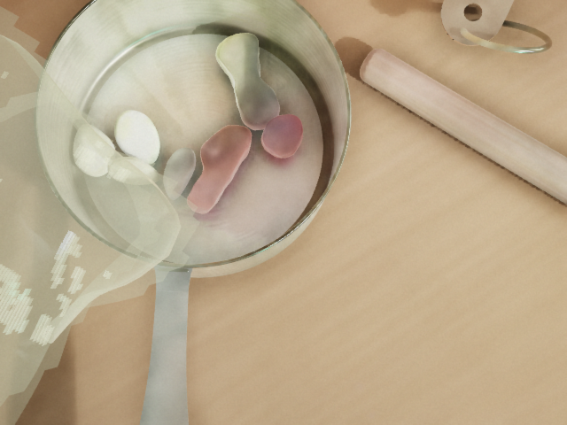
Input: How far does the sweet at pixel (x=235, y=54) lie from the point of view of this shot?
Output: Close to 0.264 m.
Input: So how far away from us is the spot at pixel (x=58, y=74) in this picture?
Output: Depth: 0.243 m.
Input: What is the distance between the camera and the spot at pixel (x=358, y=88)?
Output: 0.276 m or so.
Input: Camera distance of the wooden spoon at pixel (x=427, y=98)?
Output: About 0.265 m from the camera.
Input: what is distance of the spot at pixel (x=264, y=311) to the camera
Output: I'd say 0.263 m.
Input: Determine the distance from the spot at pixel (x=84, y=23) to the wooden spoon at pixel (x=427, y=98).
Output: Roughly 0.105 m in a straight line.
